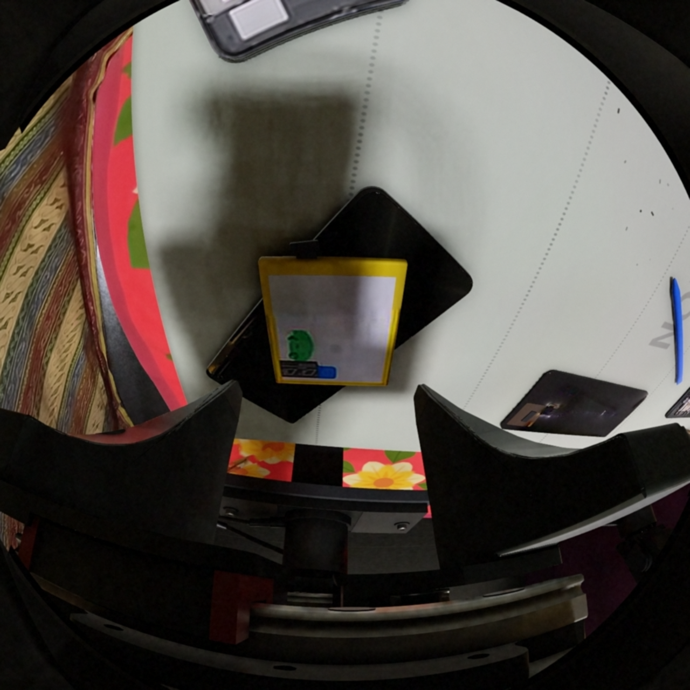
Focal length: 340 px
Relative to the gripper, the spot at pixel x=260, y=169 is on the left.
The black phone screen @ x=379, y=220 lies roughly 2.8 inches from the fingertips.
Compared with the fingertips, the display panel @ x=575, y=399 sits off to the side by 7.2 inches right.
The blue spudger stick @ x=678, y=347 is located 10.6 inches from the end effector's fingertips.
